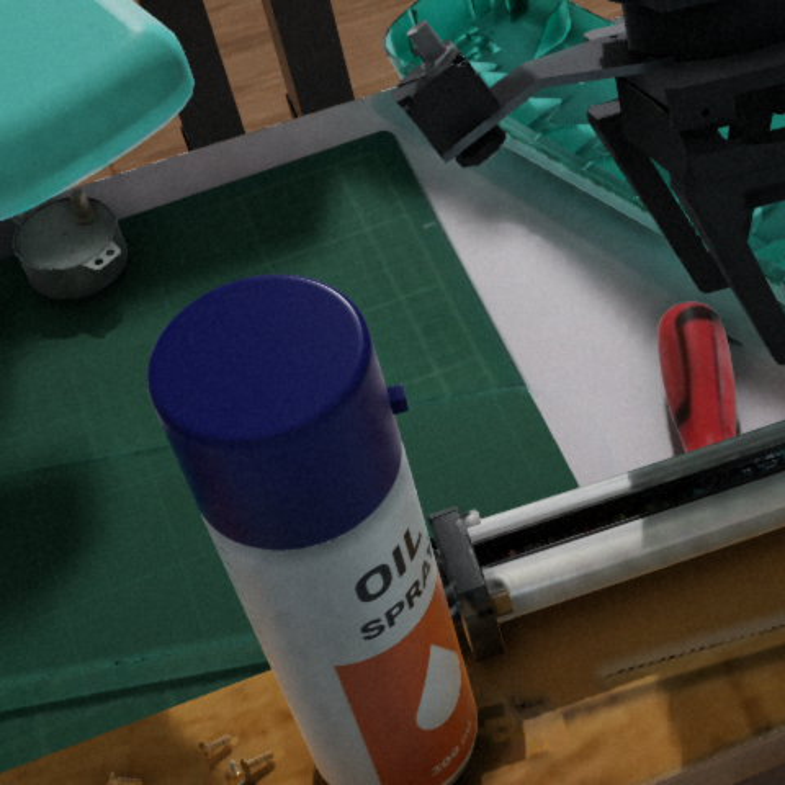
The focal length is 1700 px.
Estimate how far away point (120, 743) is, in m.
0.585
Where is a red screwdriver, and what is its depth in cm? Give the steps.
Location: (684, 349)
Edges: (662, 381), (732, 367)
Apparent size = √((732 - 662)² + (381 - 367)²) = 71 px
Actual size ≈ 3.1 cm
Distance = focal length × actual size / apparent size = 1700 × 3.1 / 71 = 74.2 cm
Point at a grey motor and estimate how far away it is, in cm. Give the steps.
Location: (85, 242)
Edges: (23, 269), (117, 224)
Apparent size = √((117 - 23)² + (269 - 224)²) = 104 px
Actual size ≈ 4.8 cm
Distance = focal length × actual size / apparent size = 1700 × 4.8 / 104 = 78.5 cm
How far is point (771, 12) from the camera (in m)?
0.527
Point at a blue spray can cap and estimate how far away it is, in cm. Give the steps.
Location: (296, 450)
Edges: (228, 283), (339, 536)
Apparent size = √((339 - 228)² + (536 - 283)²) = 276 px
Actual size ≈ 7.1 cm
Distance = focal length × actual size / apparent size = 1700 × 7.1 / 276 = 43.7 cm
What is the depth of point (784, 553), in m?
0.616
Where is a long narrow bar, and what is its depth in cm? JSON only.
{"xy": [650, 511], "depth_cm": 60.8}
